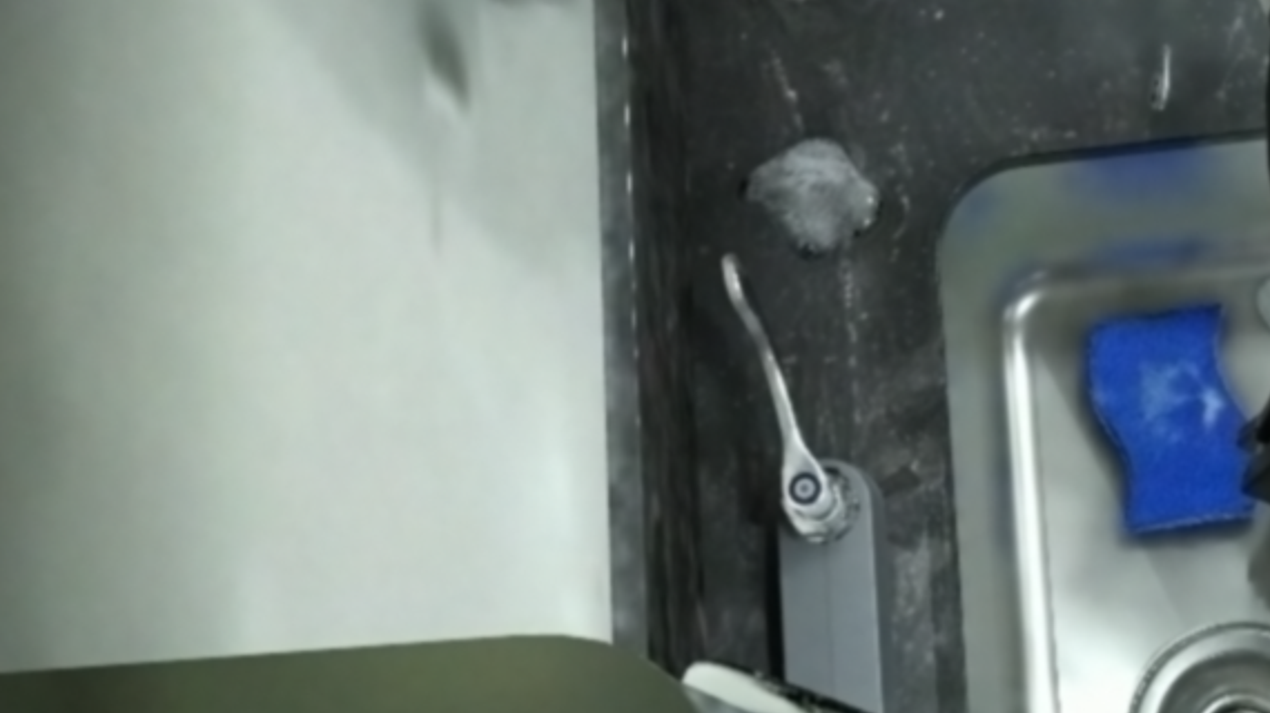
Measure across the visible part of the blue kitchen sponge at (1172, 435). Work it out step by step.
Physical size ~ 11.1 cm
Edges: (1152, 314), (1188, 525)
Size in pixels = sqrt((1188 - 1152)**2 + (525 - 314)**2) = 214 px
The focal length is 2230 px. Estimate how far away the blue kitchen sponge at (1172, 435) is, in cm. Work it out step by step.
Depth = focal length * physical size / size in pixels = 2230 * 11.1 / 214 = 115.7 cm
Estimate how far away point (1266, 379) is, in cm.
115.8
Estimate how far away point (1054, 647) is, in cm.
114.4
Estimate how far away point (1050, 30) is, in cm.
106.3
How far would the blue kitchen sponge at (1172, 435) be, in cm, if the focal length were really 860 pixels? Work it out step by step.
Depth = focal length * physical size / size in pixels = 860 * 11.1 / 214 = 44.6 cm
